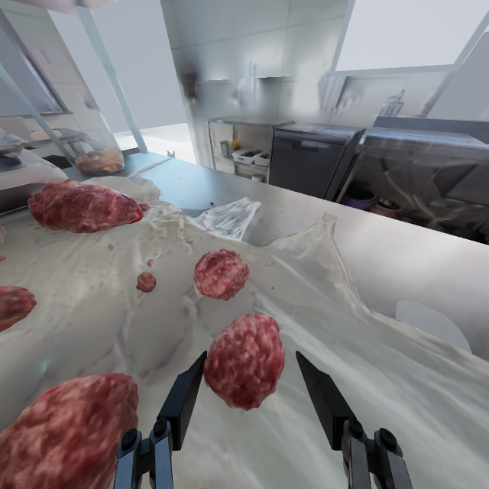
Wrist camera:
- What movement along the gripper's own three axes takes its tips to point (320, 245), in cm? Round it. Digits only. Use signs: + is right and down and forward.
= (+12, -10, +10)
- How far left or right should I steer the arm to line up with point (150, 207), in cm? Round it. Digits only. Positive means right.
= -25
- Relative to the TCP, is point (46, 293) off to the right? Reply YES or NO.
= NO
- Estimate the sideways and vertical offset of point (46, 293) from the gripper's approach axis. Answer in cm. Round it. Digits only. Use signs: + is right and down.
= (-30, -3)
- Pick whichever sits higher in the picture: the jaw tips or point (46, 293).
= point (46, 293)
